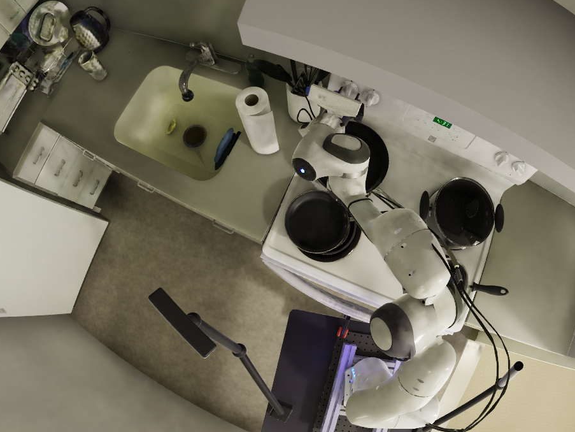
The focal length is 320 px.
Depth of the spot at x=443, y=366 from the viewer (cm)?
The distance between the lens and the spot at x=443, y=366 is 51.2 centimetres.
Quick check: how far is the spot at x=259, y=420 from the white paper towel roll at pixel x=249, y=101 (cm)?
The spot at x=259, y=420 and the white paper towel roll at pixel x=249, y=101 are 187.3 centimetres apart.
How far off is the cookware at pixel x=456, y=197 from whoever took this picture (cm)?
The distance from the camera to the cookware at pixel x=456, y=197 is 89.9 centimetres.
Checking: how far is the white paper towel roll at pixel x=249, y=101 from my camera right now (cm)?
The distance from the camera to the white paper towel roll at pixel x=249, y=101 comes out to 86.3 centimetres.
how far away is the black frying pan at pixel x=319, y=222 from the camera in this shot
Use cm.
The black frying pan at pixel x=319, y=222 is at a depth of 103.6 centimetres.
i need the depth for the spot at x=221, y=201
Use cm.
The image puts the spot at x=221, y=201 at a depth of 107.9 centimetres.
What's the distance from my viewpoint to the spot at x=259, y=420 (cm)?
Along the camera's viewing axis, the spot at x=259, y=420 is 175.3 centimetres out.
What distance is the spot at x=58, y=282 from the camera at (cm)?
The z-distance from the camera to the spot at x=58, y=282 is 162.4 centimetres.
